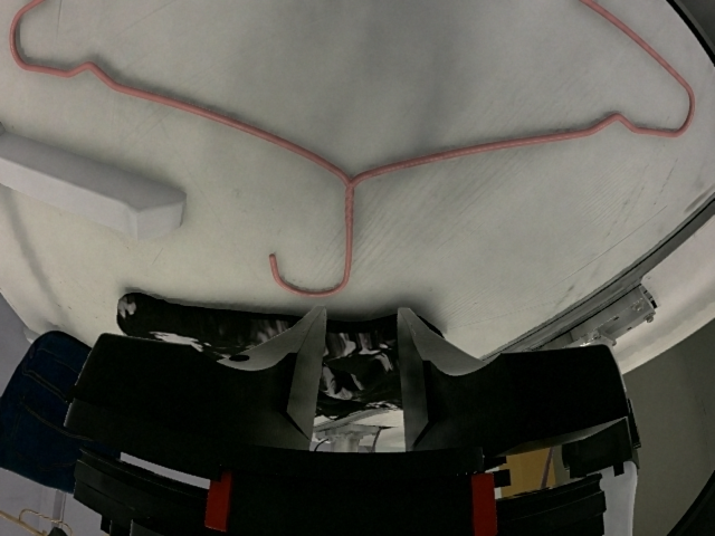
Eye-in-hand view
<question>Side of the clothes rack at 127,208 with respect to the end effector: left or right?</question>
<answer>left</answer>
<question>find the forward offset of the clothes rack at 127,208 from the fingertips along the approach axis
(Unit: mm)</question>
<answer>approximately 26 mm</answer>
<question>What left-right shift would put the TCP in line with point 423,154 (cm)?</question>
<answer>2.9 cm right</answer>
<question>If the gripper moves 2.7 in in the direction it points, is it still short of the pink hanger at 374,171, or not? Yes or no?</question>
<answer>no</answer>
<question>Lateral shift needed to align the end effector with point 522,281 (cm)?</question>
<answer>12.8 cm right</answer>
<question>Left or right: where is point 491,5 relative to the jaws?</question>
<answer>right</answer>
